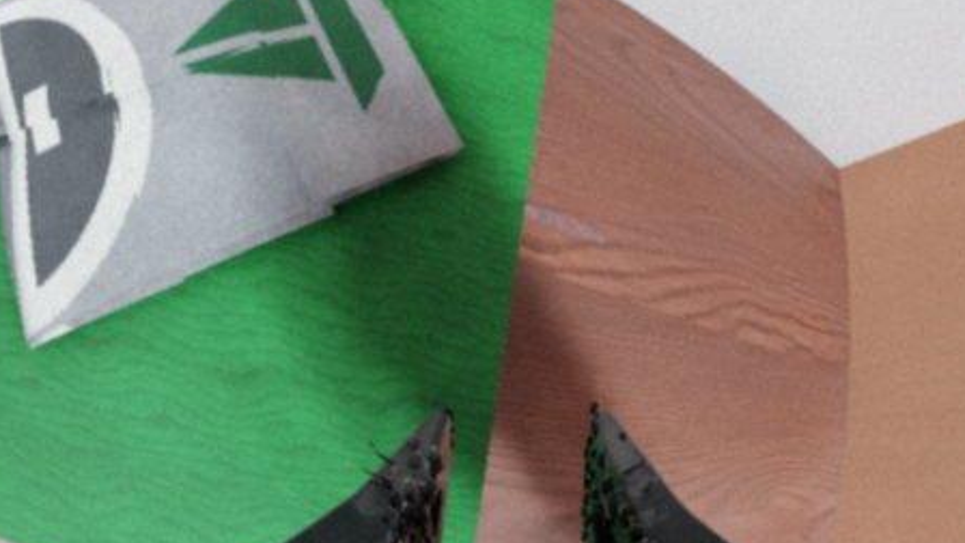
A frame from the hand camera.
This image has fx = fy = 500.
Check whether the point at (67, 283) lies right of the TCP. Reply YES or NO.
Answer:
NO
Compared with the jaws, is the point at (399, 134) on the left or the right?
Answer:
left
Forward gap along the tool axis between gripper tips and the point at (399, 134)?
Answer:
roughly 15.0 centimetres
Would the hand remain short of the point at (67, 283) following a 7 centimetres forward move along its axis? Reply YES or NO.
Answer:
NO
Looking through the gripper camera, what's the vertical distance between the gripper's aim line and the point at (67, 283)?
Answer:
up 0.4 centimetres
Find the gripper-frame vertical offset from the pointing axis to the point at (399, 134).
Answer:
up 2.6 centimetres
